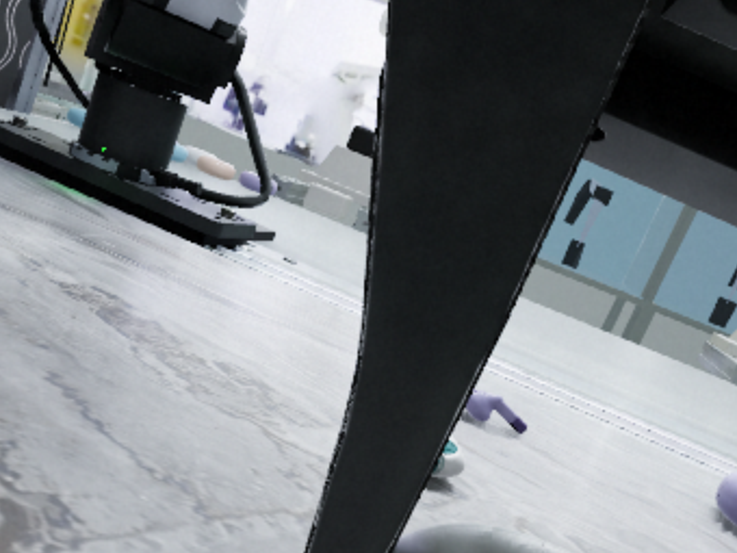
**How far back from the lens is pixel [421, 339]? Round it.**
3 inches

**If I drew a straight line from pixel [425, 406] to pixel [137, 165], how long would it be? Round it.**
19 inches

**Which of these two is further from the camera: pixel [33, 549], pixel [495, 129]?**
pixel [33, 549]

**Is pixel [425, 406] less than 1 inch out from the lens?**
no

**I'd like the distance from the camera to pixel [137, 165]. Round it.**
20 inches

